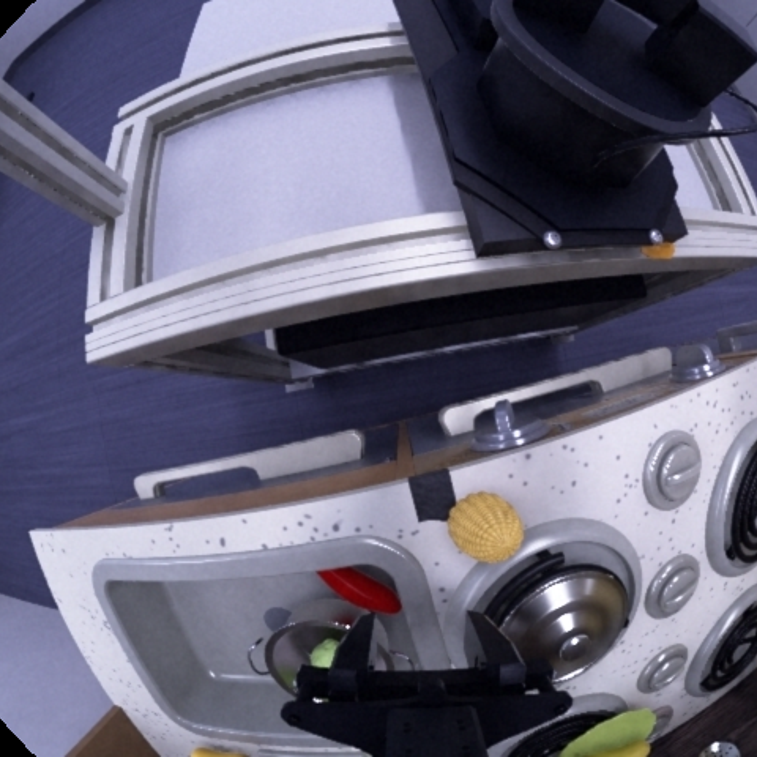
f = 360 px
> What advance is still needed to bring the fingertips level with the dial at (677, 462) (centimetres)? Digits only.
2.0
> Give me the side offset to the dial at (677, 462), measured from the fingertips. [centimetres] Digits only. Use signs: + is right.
+16.5
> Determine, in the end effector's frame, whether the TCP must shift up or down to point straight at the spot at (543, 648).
down
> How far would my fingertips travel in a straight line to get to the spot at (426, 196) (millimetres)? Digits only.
257
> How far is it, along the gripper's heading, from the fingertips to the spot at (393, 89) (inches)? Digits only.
1.2
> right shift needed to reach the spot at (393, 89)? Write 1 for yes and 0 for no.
0
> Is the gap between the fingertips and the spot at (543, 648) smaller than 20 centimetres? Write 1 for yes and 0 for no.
1
